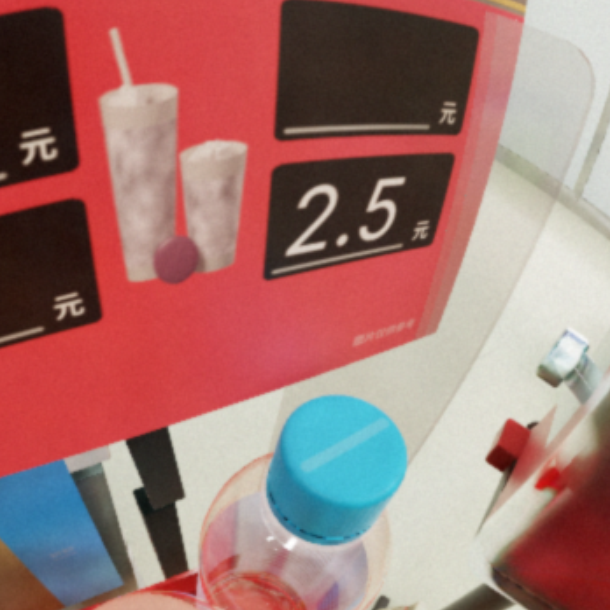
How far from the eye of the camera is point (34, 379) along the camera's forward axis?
7.1 cm

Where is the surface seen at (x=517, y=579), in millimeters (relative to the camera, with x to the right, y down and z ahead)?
(148, 168, 263)

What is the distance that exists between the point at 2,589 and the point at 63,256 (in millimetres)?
297

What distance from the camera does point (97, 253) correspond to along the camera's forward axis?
6.6cm

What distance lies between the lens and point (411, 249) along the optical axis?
0.344 ft

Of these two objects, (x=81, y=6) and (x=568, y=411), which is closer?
(x=81, y=6)

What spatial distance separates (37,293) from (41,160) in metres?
0.021

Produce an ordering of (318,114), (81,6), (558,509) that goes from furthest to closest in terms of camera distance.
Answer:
(558,509)
(318,114)
(81,6)

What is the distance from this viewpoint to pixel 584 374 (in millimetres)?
246

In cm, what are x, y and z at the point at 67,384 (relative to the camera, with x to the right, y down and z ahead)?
(-4.1, 1.3, 7.6)

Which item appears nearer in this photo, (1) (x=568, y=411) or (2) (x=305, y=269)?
(2) (x=305, y=269)

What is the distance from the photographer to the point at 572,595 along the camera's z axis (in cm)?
24.2

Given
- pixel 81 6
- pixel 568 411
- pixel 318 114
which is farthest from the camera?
pixel 568 411

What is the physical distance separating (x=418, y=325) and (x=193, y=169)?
77 mm

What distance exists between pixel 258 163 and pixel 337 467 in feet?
0.198

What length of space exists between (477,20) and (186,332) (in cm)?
8.0

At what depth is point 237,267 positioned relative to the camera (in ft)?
0.269

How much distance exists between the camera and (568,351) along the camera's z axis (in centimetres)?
25.4

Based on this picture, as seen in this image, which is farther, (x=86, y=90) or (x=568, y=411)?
(x=568, y=411)

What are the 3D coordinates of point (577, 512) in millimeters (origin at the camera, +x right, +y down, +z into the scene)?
(151, 102, 217)

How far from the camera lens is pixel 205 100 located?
62 mm

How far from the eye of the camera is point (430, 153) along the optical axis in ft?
0.299

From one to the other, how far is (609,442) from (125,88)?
0.234 metres
